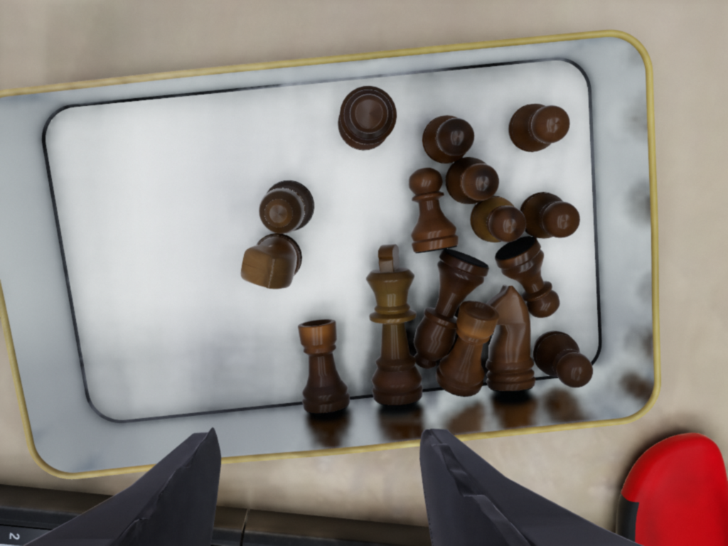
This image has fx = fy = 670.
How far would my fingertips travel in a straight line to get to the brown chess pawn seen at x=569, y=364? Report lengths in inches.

About 4.1 inches straight-line.

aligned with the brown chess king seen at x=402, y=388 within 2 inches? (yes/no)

no

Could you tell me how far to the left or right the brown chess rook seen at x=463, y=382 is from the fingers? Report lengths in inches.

My estimate is 1.8 inches right.

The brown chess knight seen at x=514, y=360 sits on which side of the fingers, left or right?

Right for the brown chess knight seen at x=514, y=360.

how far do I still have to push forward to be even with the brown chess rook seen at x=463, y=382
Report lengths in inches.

Roughly 2.2 inches ahead of the tips.

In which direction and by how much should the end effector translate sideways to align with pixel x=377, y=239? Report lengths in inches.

Best guess: 0.7 inches right.

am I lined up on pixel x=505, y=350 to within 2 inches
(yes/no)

no

